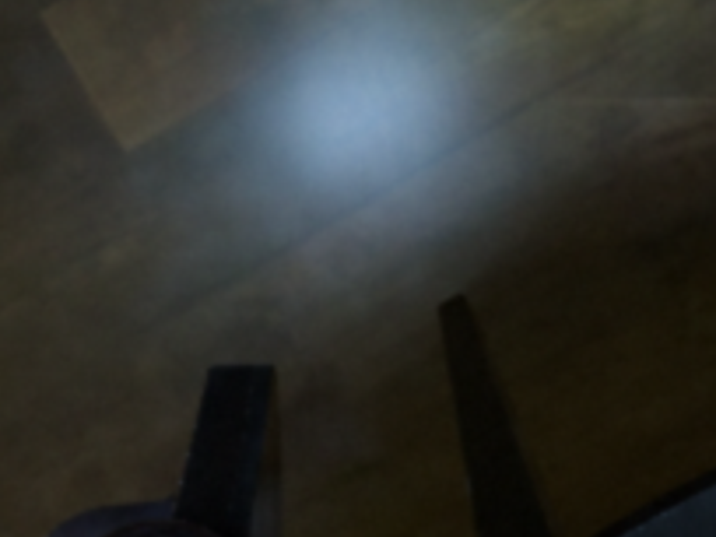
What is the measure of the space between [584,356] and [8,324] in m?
0.542

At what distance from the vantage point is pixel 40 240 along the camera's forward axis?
1.326 metres

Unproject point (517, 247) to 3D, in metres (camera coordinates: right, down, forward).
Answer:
(0.150, -0.020, 1.323)

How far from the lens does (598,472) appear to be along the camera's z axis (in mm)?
1366

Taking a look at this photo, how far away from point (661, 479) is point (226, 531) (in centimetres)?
129.5

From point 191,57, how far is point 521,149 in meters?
0.313

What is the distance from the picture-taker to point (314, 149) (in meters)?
1.307

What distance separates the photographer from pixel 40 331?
134.4 cm

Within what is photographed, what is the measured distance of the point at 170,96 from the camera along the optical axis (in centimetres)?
129.8

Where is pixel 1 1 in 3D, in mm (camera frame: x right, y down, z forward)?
(-320, -240, 1283)

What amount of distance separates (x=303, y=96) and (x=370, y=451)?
0.344 metres

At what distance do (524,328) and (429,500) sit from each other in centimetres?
19.1

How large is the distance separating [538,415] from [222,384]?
4.029ft

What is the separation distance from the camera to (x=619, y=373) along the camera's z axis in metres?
1.347

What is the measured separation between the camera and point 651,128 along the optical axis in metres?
1.300

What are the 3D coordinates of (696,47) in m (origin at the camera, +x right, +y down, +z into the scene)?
(0.310, -0.203, 1.284)

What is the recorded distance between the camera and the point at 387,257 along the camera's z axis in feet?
4.352

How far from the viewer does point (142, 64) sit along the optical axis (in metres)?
1.293
